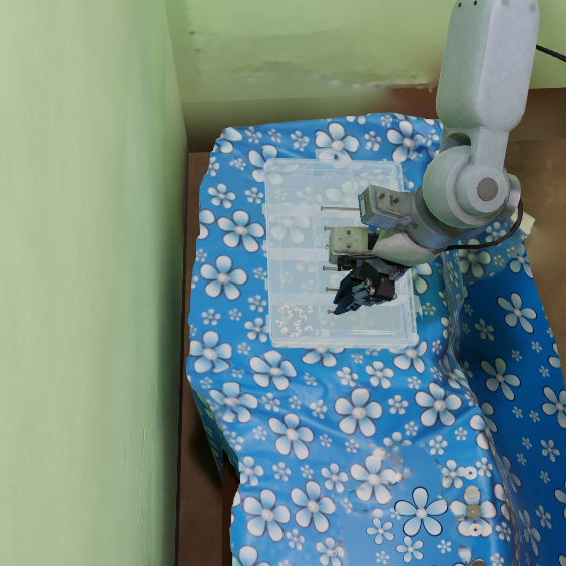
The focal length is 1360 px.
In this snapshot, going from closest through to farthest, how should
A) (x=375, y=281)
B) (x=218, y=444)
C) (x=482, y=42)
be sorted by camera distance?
(x=482, y=42), (x=375, y=281), (x=218, y=444)

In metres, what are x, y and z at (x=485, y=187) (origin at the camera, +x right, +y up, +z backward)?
(0.225, 0.106, -1.515)

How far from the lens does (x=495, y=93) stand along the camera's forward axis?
1507 millimetres

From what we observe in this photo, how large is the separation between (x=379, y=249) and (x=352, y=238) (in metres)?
0.052

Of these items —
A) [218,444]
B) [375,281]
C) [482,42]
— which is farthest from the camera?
[218,444]

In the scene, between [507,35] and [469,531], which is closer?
[507,35]

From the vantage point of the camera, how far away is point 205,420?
1.817 m

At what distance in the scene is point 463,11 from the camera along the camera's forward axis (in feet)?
5.054

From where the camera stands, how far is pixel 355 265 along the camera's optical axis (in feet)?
5.407

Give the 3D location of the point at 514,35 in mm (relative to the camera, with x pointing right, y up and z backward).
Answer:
(256, 273, -1507)

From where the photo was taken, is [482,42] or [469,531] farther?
[469,531]

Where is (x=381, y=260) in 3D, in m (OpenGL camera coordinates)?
(0.119, 0.027, -1.650)

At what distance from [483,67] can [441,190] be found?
14.3 cm

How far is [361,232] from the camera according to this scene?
1.664m

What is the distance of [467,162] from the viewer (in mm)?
1525

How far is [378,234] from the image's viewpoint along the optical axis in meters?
1.668

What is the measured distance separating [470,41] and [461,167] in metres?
0.141

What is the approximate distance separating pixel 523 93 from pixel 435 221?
180 mm

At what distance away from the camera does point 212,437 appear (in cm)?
184.7

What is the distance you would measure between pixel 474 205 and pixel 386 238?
13.8 centimetres

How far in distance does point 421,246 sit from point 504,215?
108 millimetres

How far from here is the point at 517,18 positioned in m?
1.506

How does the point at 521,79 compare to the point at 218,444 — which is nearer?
the point at 521,79
